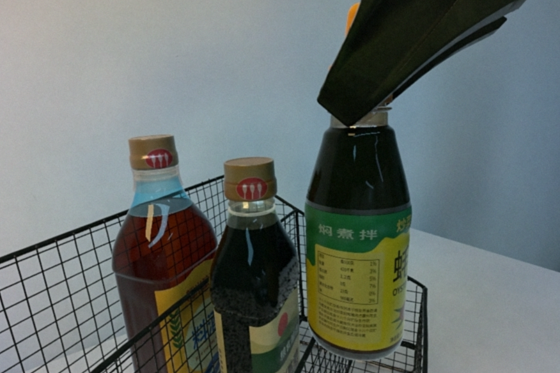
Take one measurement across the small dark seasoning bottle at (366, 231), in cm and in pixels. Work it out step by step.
Real size ≈ 5.2 cm
Edge pixels: (305, 234), (409, 230)
Size in the image = √((409 - 305)² + (234 - 230)²) = 104 px
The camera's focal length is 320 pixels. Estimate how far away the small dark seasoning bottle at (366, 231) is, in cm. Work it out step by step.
Depth = focal length × real size / size in the image = 320 × 5.2 / 104 = 16.0 cm
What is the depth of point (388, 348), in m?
0.17
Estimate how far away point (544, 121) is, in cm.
109.7
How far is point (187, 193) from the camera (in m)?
0.49
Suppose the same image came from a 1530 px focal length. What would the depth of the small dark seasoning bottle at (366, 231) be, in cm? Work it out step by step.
Depth = focal length × real size / size in the image = 1530 × 5.2 / 104 = 76.5 cm
